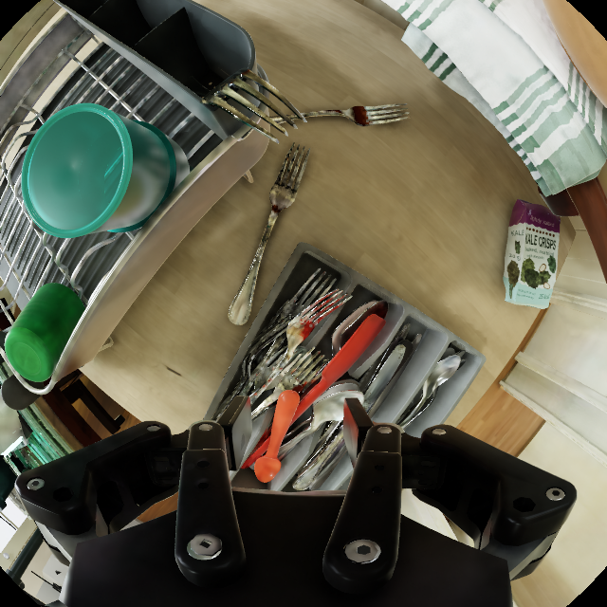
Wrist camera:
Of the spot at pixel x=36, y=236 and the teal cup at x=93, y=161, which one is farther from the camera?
The spot at pixel x=36, y=236
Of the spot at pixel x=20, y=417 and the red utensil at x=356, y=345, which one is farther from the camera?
The spot at pixel x=20, y=417
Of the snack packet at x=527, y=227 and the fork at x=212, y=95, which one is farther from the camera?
The snack packet
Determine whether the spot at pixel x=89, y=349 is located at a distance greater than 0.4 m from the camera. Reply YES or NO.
NO
